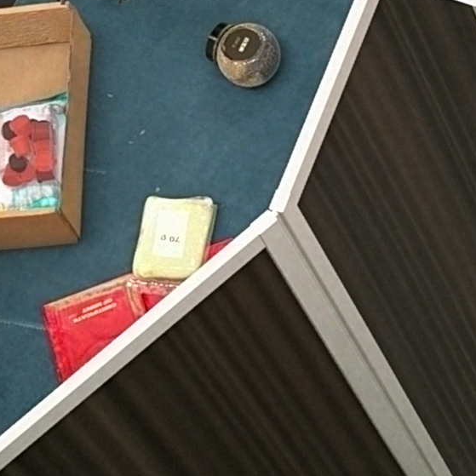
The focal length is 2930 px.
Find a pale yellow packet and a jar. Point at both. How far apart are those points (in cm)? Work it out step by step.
Pale yellow packet: pixel (174, 230), depth ≈ 446.0 cm
Jar: pixel (245, 47), depth ≈ 452.8 cm
Difference across the image ≈ 30.1 cm
Depth difference = 452.8 - 446.0 = 6.8 cm
Total distance = √(difference across the image² + depth difference²) = √(30.1² + 6.8²) = 30.9 cm
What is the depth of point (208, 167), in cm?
453.2
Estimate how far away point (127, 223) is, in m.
4.529
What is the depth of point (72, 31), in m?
4.589
